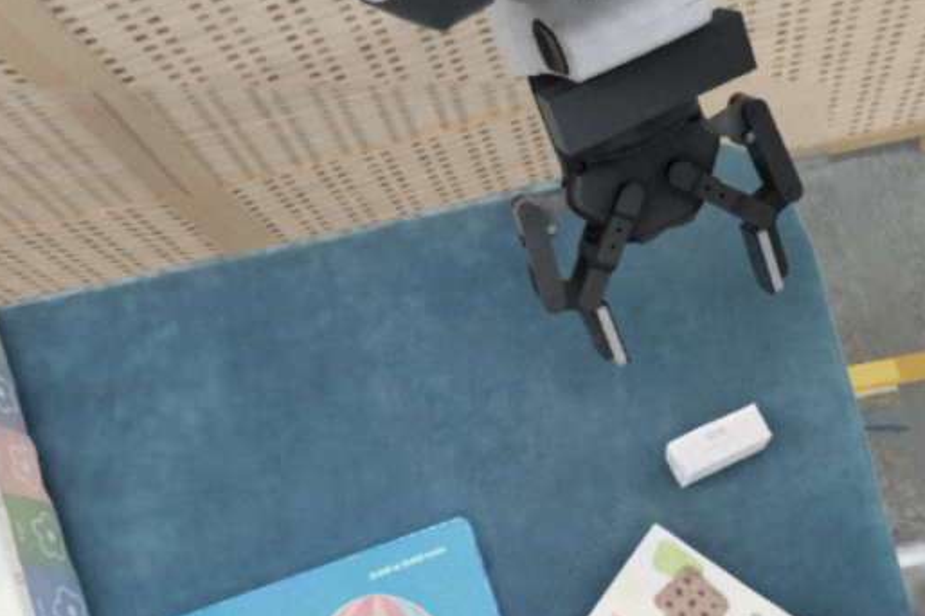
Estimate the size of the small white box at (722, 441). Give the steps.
Real size ≈ 6.5 cm
Opposite edges: (671, 467), (763, 421)
Size in the image = sqrt((763 - 671)^2 + (467 - 421)^2) = 103 px
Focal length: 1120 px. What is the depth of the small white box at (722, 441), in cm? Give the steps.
Distance = focal length * real size / size in the image = 1120 * 6.5 / 103 = 70.7 cm
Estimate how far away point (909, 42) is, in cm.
134.2
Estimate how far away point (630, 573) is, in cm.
66.9
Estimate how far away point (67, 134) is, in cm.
115.7
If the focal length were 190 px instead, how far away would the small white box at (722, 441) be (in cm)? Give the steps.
Distance = focal length * real size / size in the image = 190 * 6.5 / 103 = 12.0 cm
